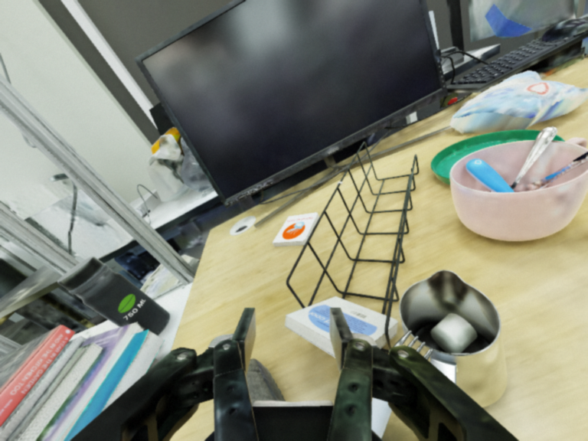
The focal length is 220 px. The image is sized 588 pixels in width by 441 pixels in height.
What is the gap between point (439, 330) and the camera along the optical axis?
222 mm

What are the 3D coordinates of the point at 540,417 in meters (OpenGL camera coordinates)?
(0.193, -0.154, -0.173)

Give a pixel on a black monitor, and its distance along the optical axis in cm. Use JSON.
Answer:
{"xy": [267, 100], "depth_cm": 60.2}

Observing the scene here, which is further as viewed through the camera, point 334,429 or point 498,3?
point 498,3

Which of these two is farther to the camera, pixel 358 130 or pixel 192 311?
pixel 358 130

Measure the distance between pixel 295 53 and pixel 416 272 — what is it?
0.596 m

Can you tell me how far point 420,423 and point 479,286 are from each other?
0.798 ft

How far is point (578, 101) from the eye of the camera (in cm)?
41.6

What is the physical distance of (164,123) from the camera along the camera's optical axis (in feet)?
4.016

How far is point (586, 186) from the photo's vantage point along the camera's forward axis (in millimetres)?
230

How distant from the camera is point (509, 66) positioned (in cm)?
59.5

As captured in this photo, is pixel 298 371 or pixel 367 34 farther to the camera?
pixel 367 34

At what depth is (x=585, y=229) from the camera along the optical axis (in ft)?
0.868

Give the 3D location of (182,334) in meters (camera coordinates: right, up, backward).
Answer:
(-0.214, -0.220, -0.424)

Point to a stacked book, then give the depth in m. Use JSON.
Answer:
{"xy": [54, 406], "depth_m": 0.358}

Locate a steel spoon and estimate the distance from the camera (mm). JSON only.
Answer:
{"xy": [540, 142], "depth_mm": 282}

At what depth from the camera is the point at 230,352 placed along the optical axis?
102 millimetres

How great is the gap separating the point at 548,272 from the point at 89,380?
28.31 inches

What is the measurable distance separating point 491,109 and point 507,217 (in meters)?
0.363

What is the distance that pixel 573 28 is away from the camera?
0.561 m
